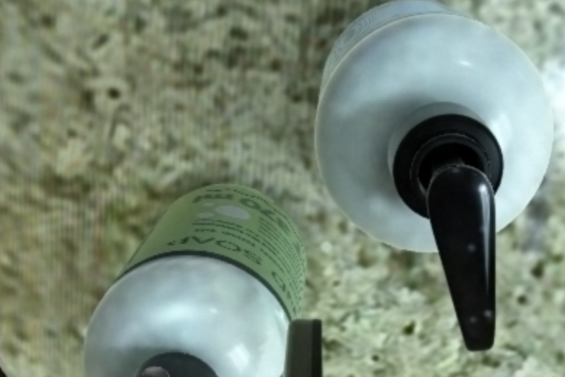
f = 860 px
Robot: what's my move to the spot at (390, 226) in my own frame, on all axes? left 1.0 centimetres, then up 0.6 centimetres, then forward 7.4 centimetres
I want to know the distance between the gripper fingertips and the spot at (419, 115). 7.0 centimetres
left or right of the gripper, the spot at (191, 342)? left
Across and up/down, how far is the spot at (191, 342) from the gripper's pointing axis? left 6.7 centimetres, then down 2.9 centimetres
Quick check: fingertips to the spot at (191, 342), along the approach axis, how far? 7.1 centimetres
